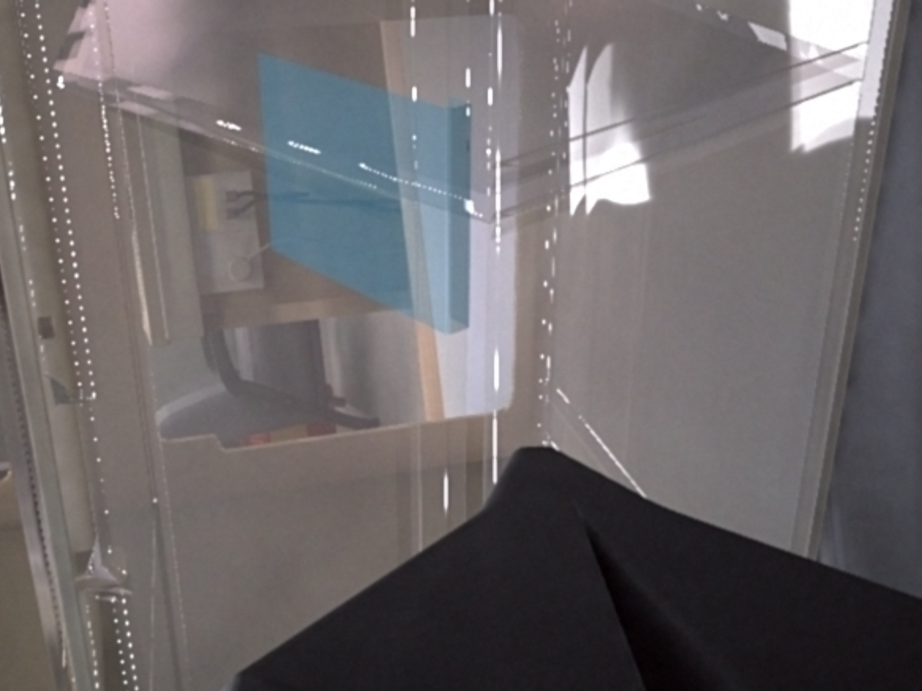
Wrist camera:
> Can you tell me the distance from the gripper's fingers to the surface at x=897, y=153?
(1) 40 millimetres (2) 83 millimetres (3) 9 millimetres (4) 19 millimetres
(2) 83 millimetres
> Could you work out how far sideways the hand has to go to line up with the surface at x=916, y=56?
(1) 56 millimetres right (2) 56 millimetres left
(1) 56 millimetres right
> Current distance from fingertips to the surface at x=10, y=286?
(1) 200 millimetres (2) 92 millimetres
(2) 92 millimetres
> wrist cam: the surface at x=916, y=56 above or below the jaws' center line, how far
(1) 35 millimetres up (2) 35 millimetres down
(1) 35 millimetres up
